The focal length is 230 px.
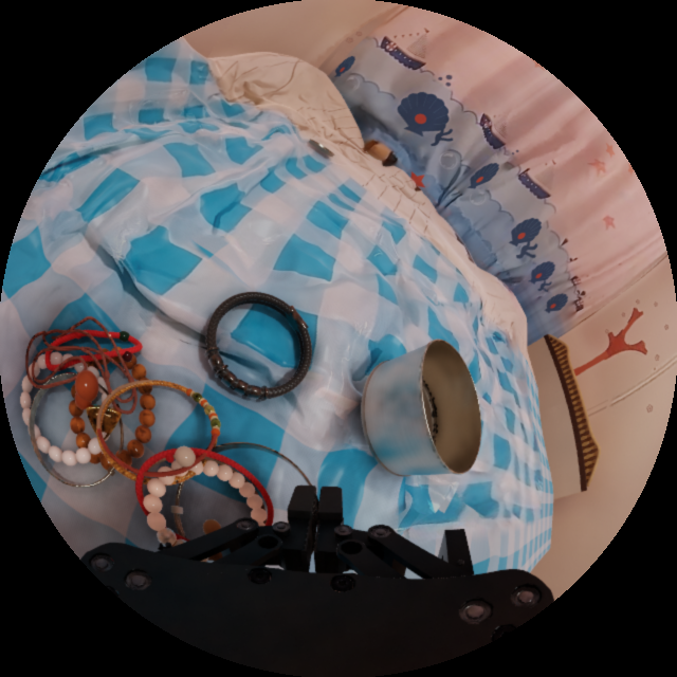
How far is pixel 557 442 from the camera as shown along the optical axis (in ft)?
2.477

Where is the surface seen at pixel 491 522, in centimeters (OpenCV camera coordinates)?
(19.3, 23.1, 18.5)

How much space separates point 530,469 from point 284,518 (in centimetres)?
64.6

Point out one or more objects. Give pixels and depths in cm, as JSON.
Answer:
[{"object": "dark braided bangle", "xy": [211, 342], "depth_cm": 12.4}, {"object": "brown bead bracelet", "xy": [143, 436], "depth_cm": 8.7}, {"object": "metal tin", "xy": [434, 405], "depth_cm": 21.2}, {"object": "thin braided cord bracelet", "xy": [120, 390], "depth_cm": 8.4}, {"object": "thin metal bangle", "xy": [305, 477], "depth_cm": 8.1}, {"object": "pale bead bracelet", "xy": [235, 477], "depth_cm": 8.6}]

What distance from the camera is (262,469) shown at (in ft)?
0.368

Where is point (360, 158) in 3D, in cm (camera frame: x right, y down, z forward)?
(7.4, -61.9, 63.7)

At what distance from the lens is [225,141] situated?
8.54 inches

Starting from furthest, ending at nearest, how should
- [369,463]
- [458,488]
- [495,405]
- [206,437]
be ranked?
1. [495,405]
2. [458,488]
3. [369,463]
4. [206,437]

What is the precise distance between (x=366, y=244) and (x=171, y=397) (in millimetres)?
336

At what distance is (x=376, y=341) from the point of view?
0.730 feet

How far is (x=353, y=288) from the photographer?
239 mm

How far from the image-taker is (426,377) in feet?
0.694

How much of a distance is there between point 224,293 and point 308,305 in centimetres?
7.3

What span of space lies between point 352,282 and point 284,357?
0.117 meters

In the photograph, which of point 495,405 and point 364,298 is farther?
point 495,405

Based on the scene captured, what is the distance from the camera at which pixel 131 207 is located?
0.384 feet

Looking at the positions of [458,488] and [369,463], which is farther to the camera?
[458,488]

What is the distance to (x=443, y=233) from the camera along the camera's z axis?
773 millimetres
